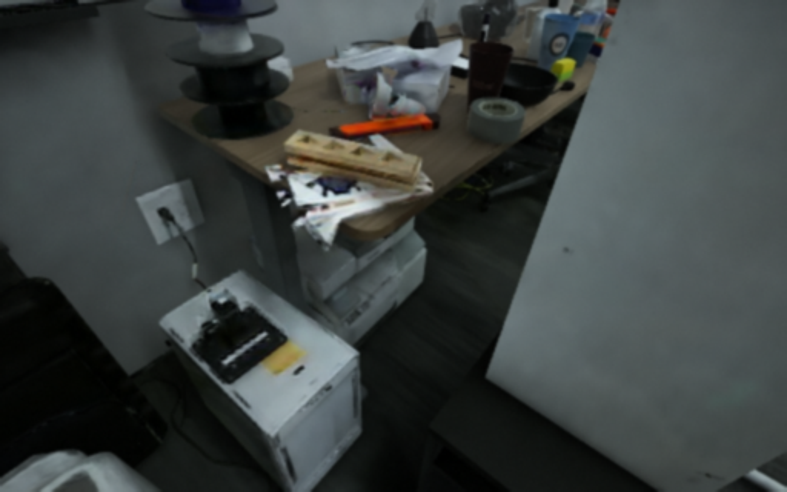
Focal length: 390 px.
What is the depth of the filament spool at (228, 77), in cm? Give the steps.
True size: about 19.4 cm
Endpoints: (183, 80), (286, 75)
Apparent size = sqrt((286 - 183)^2 + (80 - 75)^2) = 103 px
Depth = focal length * true size / apparent size = 390 * 19.4 / 103 = 73.5 cm
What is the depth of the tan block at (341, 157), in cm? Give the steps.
True size: about 23.0 cm
Endpoints: (284, 143), (419, 176)
Apparent size = sqrt((419 - 284)^2 + (176 - 143)^2) = 139 px
Depth = focal length * true size / apparent size = 390 * 23.0 / 139 = 64.5 cm
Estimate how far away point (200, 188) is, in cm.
102.7
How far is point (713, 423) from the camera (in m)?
0.42
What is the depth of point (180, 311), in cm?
83.8
